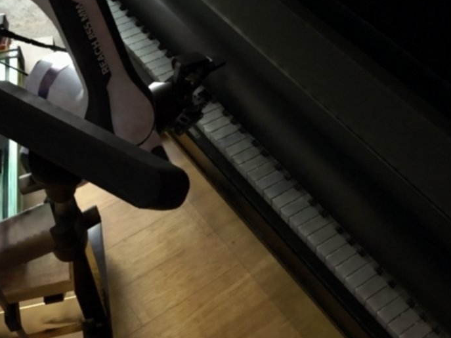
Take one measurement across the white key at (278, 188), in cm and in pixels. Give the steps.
Real size ≈ 5.1 cm
Edges: (265, 200), (287, 181)
Apparent size = sqrt((287 - 265)^2 + (200 - 181)^2) = 29 px
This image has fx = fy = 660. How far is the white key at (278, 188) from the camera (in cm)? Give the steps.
Depth = focal length * real size / apparent size = 660 * 5.1 / 29 = 116.1 cm
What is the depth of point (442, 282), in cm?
82.2
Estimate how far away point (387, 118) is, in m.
1.165
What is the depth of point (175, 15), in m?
1.160
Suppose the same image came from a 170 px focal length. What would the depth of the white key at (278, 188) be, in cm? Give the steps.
Depth = focal length * real size / apparent size = 170 * 5.1 / 29 = 29.9 cm
